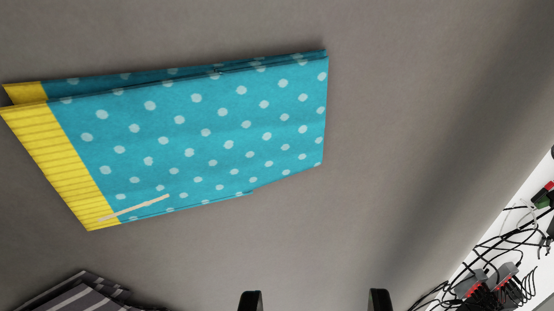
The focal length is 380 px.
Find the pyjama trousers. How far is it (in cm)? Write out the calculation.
Location: (103, 169)
Edges: (33, 159), (324, 127)
Size in pixels = √((324 - 33)² + (159 - 127)²) = 293 px
Actual size ≈ 24.8 cm
Distance = focal length × actual size / size in pixels = 380 × 24.8 / 293 = 32.2 cm
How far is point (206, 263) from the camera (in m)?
0.50
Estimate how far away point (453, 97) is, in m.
0.43
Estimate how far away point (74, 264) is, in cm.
42.4
